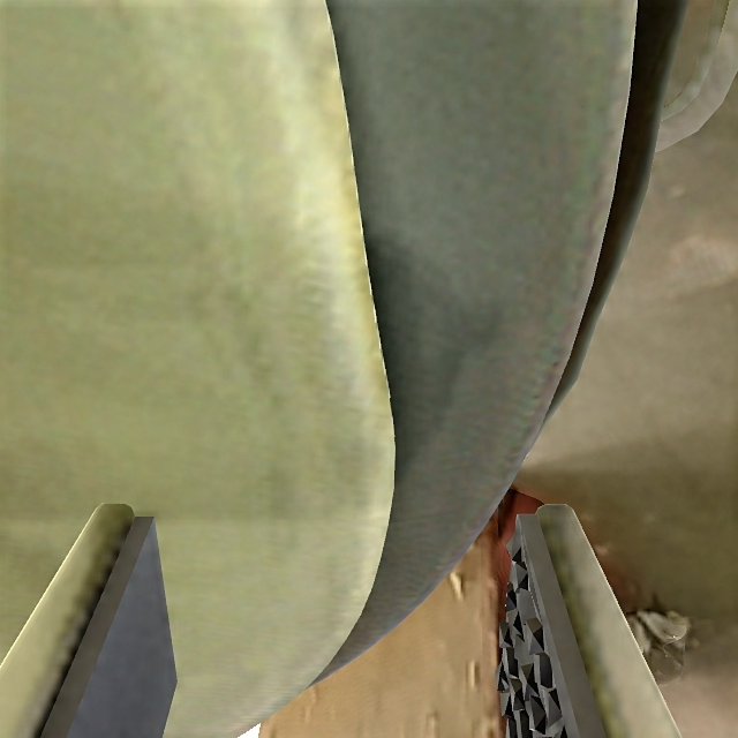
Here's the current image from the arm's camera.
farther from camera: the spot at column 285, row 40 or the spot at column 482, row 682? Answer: the spot at column 482, row 682
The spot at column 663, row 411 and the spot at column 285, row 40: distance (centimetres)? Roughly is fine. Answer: 117 cm
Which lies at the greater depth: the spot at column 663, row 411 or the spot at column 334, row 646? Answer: the spot at column 663, row 411
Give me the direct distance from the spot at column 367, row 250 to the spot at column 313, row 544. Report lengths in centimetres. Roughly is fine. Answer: 6 cm
